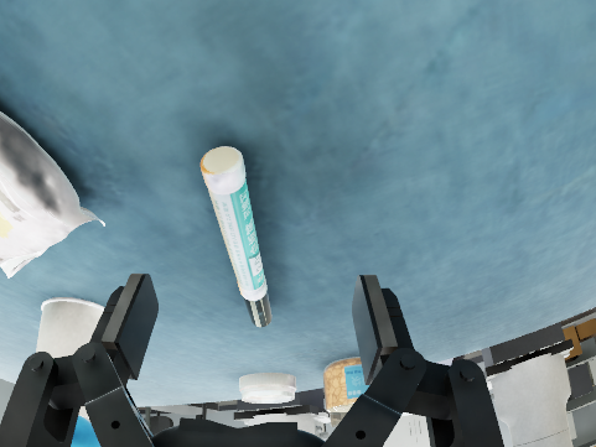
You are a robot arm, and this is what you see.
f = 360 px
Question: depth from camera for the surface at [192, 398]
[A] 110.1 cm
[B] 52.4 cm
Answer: [B]

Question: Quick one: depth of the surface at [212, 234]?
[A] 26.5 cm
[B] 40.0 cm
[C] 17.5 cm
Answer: [C]

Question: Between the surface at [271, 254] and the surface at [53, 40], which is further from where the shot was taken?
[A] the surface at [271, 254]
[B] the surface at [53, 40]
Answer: [A]

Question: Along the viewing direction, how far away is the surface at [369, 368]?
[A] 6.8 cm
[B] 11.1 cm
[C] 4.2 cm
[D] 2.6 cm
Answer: [B]

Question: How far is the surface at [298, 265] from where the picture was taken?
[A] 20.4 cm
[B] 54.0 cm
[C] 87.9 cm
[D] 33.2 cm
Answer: [A]

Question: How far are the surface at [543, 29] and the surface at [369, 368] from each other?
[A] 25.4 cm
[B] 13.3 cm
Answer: [B]

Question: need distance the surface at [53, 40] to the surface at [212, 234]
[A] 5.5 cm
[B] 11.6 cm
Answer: [B]

